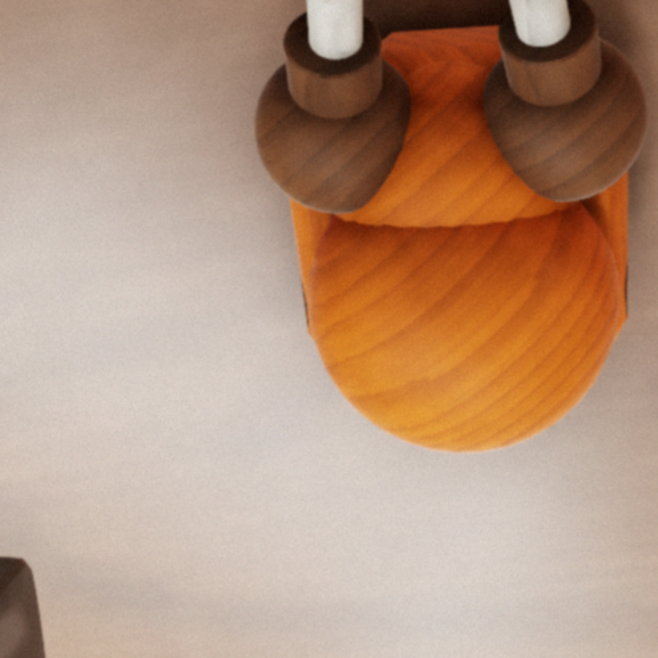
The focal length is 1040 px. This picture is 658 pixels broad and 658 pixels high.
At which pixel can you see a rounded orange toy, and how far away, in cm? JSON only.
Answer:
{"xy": [414, 311], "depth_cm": 12.3}

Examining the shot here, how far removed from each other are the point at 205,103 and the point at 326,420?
58mm

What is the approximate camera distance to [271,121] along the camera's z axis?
123 mm

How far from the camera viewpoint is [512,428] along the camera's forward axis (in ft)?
0.428

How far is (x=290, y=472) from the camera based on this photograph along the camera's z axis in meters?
0.188

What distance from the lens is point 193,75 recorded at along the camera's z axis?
6.17 inches

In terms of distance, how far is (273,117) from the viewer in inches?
4.84

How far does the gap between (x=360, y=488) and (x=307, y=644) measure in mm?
39

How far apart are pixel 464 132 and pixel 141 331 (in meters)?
0.078

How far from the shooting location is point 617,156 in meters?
0.118

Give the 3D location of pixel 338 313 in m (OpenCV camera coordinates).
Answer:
(0.001, -0.002, 0.130)

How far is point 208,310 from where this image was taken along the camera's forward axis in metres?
0.175

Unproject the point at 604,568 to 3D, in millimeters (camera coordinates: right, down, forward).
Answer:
(51, 44, 189)

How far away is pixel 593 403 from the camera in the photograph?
173 mm
